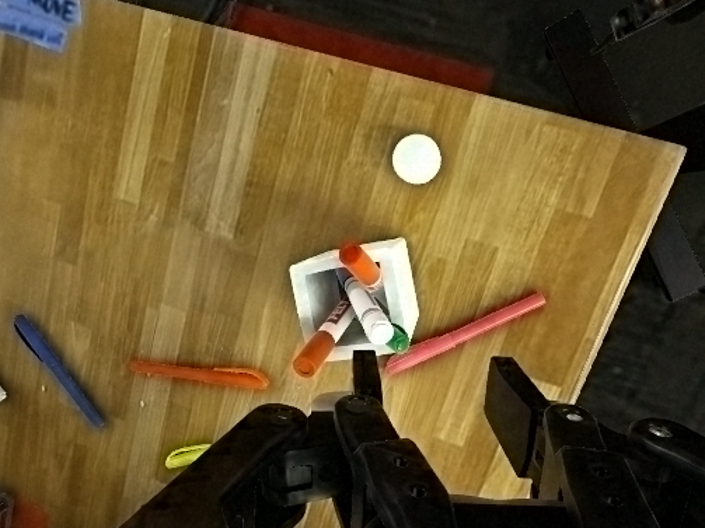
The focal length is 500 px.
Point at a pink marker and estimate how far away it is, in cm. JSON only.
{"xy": [522, 304], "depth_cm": 38.0}
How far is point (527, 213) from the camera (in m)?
0.376
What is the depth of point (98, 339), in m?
0.485
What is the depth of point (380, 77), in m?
0.382
